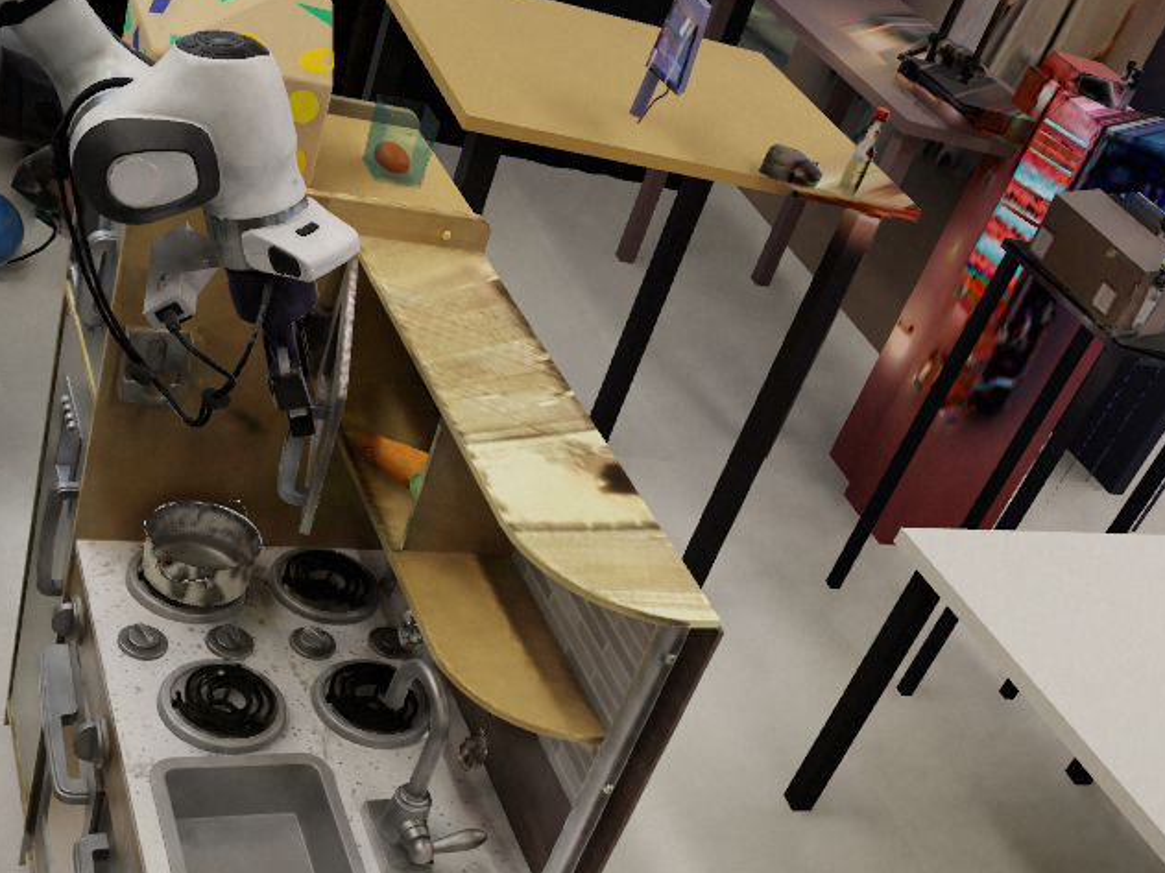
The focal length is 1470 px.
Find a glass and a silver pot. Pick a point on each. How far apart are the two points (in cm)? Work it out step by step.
Glass: at (401, 141), depth ≈ 160.3 cm
Silver pot: at (204, 550), depth ≈ 170.8 cm
Gap across the image ≈ 50.4 cm
Depth gap = 170.8 - 160.3 = 10.5 cm
Distance = √(gap across the image² + depth gap²) = √(50.4² + 10.5²) = 51.5 cm
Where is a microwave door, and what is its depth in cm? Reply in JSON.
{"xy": [322, 442], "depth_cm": 136.8}
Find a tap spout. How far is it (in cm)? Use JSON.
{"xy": [434, 752], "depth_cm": 139.4}
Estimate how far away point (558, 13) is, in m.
2.71
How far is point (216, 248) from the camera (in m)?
1.22
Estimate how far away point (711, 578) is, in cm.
314.1
